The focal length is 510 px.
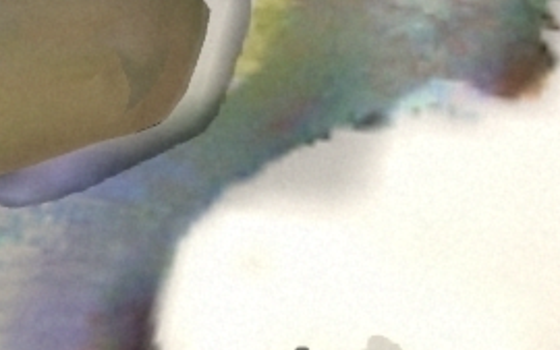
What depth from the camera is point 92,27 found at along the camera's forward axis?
160 mm

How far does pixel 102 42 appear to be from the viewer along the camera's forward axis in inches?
6.35

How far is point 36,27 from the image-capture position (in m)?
0.16

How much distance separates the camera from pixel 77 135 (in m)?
0.17

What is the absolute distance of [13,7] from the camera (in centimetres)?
15.5

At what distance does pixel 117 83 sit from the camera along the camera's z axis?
0.16m
